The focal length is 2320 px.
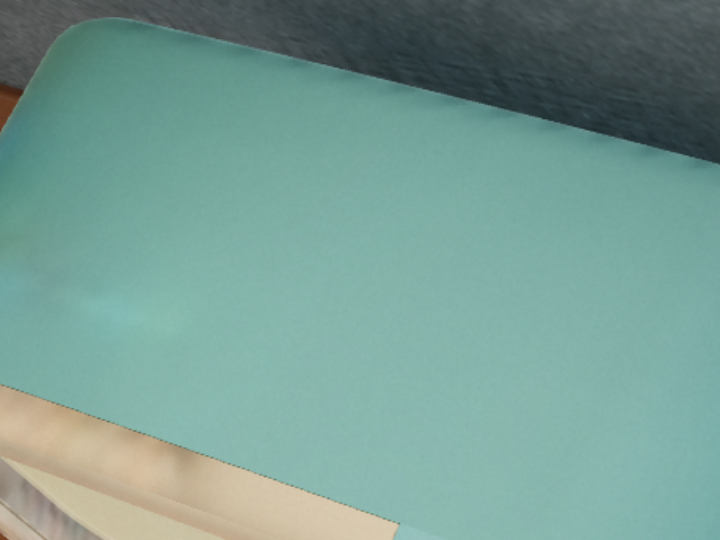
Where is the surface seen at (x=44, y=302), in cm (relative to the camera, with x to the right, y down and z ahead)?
(-6.8, 0.7, 50.3)

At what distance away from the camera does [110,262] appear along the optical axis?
50.1 centimetres

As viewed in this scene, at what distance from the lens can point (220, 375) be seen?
1.565ft

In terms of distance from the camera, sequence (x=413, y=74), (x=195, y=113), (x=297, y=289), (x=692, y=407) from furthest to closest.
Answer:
1. (x=413, y=74)
2. (x=195, y=113)
3. (x=297, y=289)
4. (x=692, y=407)

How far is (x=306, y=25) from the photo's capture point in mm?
597

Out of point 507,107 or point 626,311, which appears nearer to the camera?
point 626,311

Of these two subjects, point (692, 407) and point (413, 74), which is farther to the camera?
point (413, 74)

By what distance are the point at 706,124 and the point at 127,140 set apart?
13.3cm

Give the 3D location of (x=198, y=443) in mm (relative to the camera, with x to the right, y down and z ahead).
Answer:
(-33, 35, 471)

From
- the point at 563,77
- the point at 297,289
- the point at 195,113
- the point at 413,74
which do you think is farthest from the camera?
the point at 413,74

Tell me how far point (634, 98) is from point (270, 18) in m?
0.110

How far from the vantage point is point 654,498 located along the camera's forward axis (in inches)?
17.16

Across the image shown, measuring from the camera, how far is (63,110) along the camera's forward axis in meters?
0.528

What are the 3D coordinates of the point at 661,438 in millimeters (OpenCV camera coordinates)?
(57, 32, 440)

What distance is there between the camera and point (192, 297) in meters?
0.489

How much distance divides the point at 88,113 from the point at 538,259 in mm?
119

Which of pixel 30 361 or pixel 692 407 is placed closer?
pixel 692 407

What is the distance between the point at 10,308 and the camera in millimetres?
505

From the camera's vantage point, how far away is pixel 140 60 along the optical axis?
527 mm

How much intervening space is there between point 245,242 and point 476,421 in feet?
0.232

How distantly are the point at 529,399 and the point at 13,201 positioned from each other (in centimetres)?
13.7

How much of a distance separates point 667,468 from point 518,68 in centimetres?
14.9

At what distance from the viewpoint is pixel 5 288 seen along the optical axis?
1.669 feet
